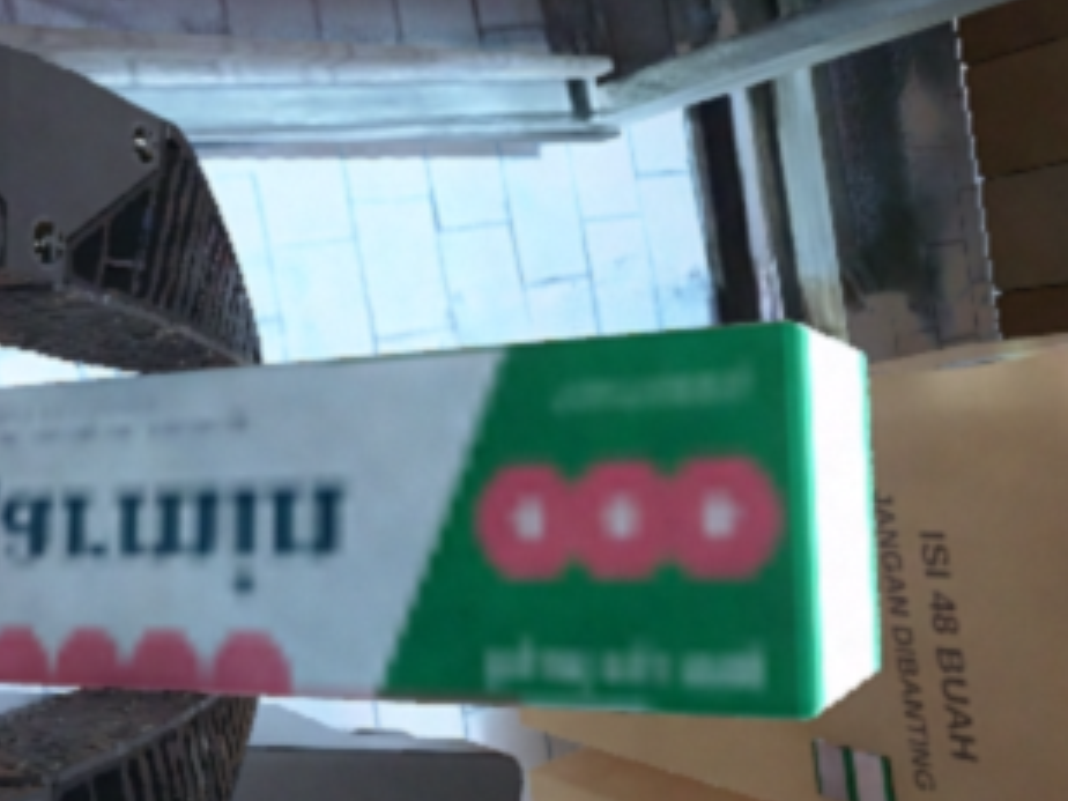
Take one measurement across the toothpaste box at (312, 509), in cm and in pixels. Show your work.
Actual size ≈ 4.3 cm
Endpoints: (312, 361), (312, 700)
Apparent size = 700 − 361 = 339 px
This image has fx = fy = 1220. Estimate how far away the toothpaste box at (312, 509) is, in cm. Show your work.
Depth = focal length × actual size / apparent size = 1220 × 4.3 / 339 = 15.5 cm
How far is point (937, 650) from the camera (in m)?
0.853
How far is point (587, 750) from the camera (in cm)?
140.7
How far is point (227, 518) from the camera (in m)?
0.162
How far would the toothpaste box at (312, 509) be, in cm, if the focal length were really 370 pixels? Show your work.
Depth = focal length × actual size / apparent size = 370 × 4.3 / 339 = 4.7 cm
